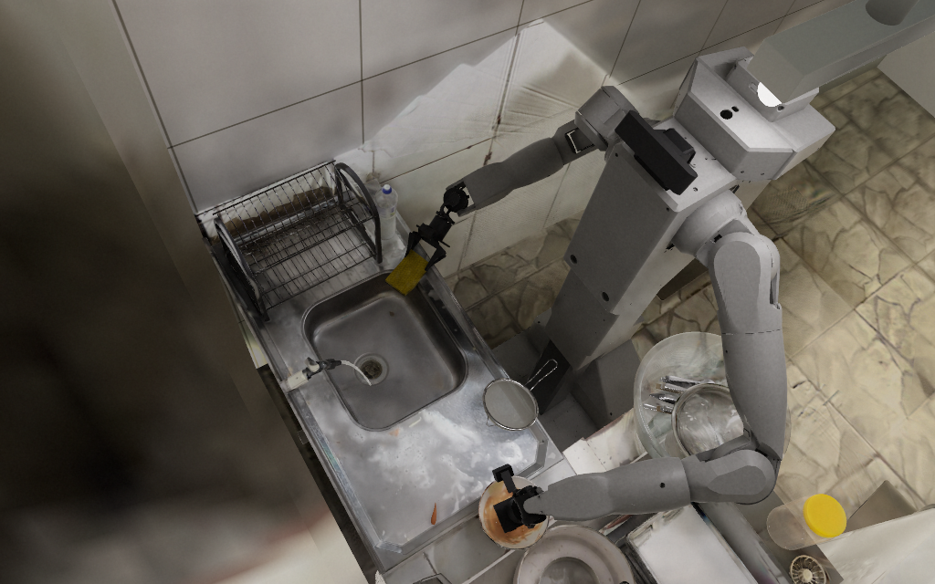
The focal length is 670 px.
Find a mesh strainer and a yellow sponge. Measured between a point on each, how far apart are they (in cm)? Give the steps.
Mesh strainer: pixel (506, 414), depth ~ 178.2 cm
Yellow sponge: pixel (405, 273), depth ~ 193.5 cm
Difference across the image ~ 47.1 cm
Depth difference = 193.5 - 178.2 = 15.3 cm
Distance = sqrt(difference across the image**2 + depth difference**2) = sqrt(47.1**2 + 15.3**2) = 49.5 cm
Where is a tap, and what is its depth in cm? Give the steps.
Location: (291, 385)
Edge pixels: (281, 388), (334, 359)
Size in pixels = sqrt((334 - 281)**2 + (388 - 359)**2) = 60 px
Real size ~ 13.9 cm
Depth = focal length * real size / size in pixels = 670 * 13.9 / 60 = 155.2 cm
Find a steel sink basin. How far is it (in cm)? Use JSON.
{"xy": [429, 321], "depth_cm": 197.1}
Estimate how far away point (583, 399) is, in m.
2.466
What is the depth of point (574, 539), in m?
2.070
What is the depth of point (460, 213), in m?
1.926
